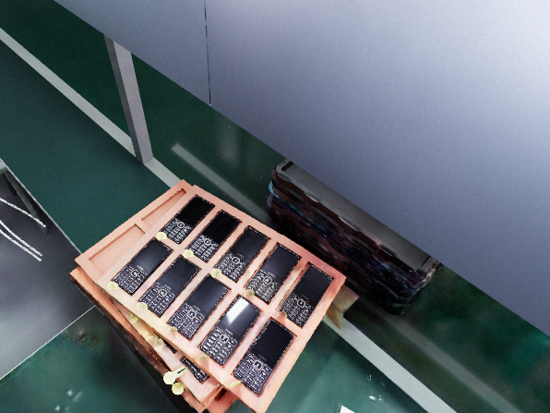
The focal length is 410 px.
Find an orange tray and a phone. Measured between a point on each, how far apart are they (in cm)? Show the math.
Orange tray: at (216, 370), depth: about 74.1 cm
Phone: at (221, 227), depth: about 92.9 cm
Gap in the image plane: about 23.7 cm
Depth gap = 92.9 - 74.1 = 18.8 cm
Distance = sqrt(gap in the image plane^2 + depth gap^2) = sqrt(23.7^2 + 18.8^2) = 30.3 cm
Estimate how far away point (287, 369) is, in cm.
74.7
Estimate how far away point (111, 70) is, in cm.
152.8
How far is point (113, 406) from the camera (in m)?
1.100
